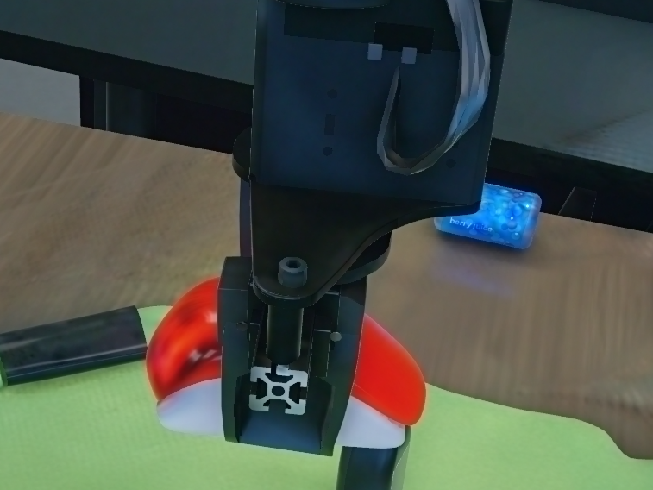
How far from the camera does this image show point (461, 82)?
0.22 meters

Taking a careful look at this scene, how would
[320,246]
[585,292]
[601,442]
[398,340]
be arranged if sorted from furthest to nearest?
[585,292] > [398,340] > [601,442] > [320,246]

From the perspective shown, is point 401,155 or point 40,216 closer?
point 401,155

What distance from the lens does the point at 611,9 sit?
893 millimetres

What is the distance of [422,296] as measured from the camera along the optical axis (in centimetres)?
46.9

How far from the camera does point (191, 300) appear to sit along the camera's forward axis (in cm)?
29.5

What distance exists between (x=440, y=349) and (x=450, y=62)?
0.22 m

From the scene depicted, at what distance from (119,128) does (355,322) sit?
0.60 meters

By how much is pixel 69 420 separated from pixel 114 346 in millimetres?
30

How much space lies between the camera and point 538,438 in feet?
1.34

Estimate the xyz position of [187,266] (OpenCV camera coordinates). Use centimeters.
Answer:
(-5.0, 0.8, 47.1)

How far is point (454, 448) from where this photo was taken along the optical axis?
0.40m

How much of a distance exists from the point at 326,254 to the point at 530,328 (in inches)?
9.17

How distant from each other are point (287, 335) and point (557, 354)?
0.756 feet

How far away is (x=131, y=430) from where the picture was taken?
1.301ft

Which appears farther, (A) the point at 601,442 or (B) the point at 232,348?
(A) the point at 601,442

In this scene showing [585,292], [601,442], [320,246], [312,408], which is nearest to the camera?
[320,246]

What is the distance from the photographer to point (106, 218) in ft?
1.61

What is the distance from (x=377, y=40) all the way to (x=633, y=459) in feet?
0.69

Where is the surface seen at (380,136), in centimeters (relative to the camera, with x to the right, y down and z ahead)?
(1.0, -2.0, 24.0)

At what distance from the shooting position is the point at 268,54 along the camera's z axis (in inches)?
9.53

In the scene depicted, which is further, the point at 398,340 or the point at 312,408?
the point at 398,340

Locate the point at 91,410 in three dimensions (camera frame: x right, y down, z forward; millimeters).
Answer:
(-72, 51, 402)
